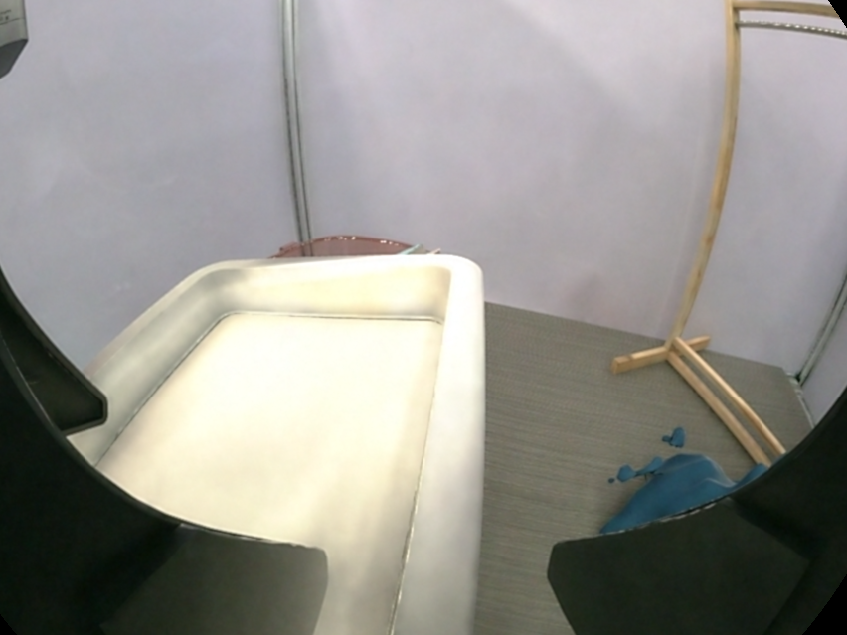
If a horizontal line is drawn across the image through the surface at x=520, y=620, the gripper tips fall above it.
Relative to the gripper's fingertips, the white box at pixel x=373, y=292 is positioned 29 millimeters to the left, 61 millimeters up and 134 millimeters forward.
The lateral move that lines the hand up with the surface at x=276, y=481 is 58 millimeters to the left.
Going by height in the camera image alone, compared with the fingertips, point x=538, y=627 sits lower.
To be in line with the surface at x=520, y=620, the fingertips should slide 92 millimeters to the right.
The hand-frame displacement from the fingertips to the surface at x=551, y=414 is 184 millimeters to the right, 104 millimeters down and 365 millimeters forward.
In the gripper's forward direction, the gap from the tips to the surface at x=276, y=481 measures 45 millimeters.
